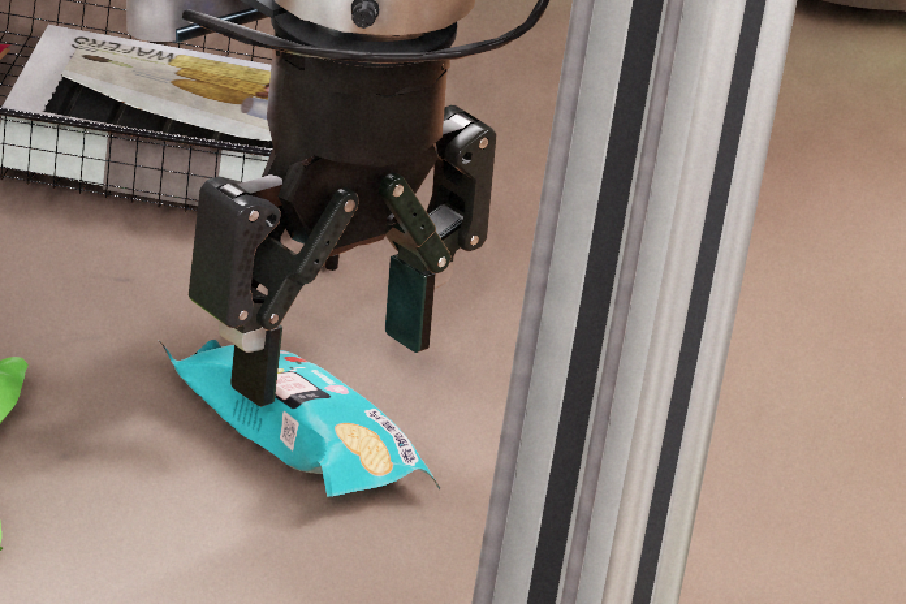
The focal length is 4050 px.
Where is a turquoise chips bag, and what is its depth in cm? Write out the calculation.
Location: (362, 452)
Edge pixels: (270, 452), (329, 372)
Size in pixels = √((329 − 270)² + (452 − 372)²) = 99 px
Actual size ≈ 4.5 cm
Distance from the camera = focal length × actual size / size in pixels = 4050 × 4.5 / 99 = 184.1 cm
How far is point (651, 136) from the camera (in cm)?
104.9
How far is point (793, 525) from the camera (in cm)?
174.2
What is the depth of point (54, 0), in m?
2.125
